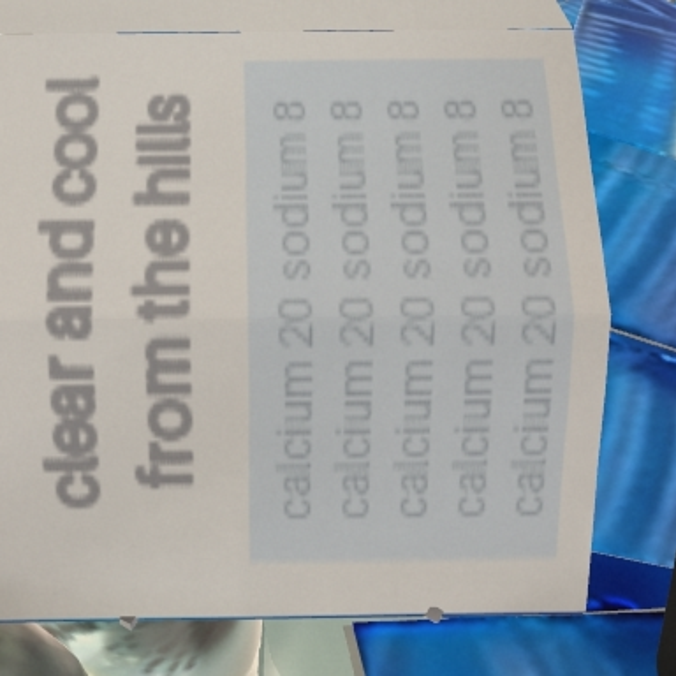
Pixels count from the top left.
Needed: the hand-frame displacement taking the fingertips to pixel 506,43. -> right 21 millimeters / up 49 millimeters / forward 17 millimeters
